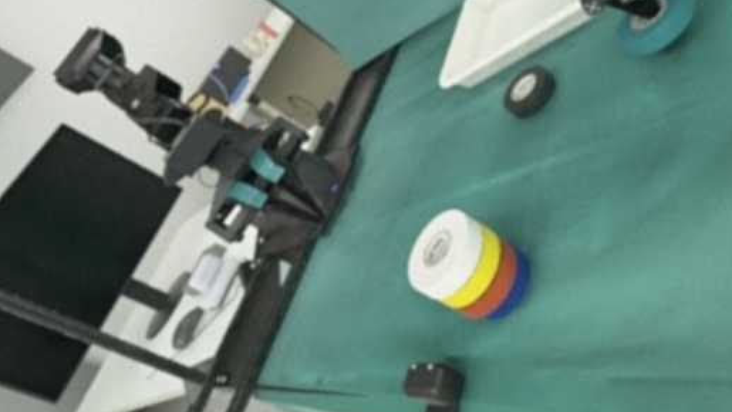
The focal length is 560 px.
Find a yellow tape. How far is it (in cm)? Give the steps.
Position in the image: (485, 269)
Edge pixels: (456, 306), (493, 233)
Size in the image = √((493 - 456)² + (306 - 233)²) = 82 px
Physical size ≈ 7.1 cm
Distance from the camera = focal length · physical size / size in the image = 560 · 7.1 / 82 = 48.5 cm
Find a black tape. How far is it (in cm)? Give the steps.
Position in the image: (515, 101)
Edge pixels: (509, 112), (549, 71)
Size in the image = √((549 - 509)² + (112 - 71)²) = 57 px
Physical size ≈ 6.5 cm
Distance from the camera = focal length · physical size / size in the image = 560 · 6.5 / 57 = 63.9 cm
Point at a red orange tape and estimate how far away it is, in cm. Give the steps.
Position in the image: (503, 269)
Edge pixels: (470, 316), (512, 248)
Size in the image = √((512 - 470)² + (316 - 248)²) = 80 px
Physical size ≈ 7.0 cm
Distance from the camera = focal length · physical size / size in the image = 560 · 7.0 / 80 = 49.0 cm
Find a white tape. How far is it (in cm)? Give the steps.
Position in the image: (424, 259)
Edge pixels: (421, 291), (470, 218)
Size in the image = √((470 - 421)² + (291 - 218)²) = 88 px
Physical size ≈ 7.4 cm
Distance from the camera = focal length · physical size / size in the image = 560 · 7.4 / 88 = 47.1 cm
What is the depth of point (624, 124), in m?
0.527
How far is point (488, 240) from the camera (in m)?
0.487
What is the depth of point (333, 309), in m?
0.770
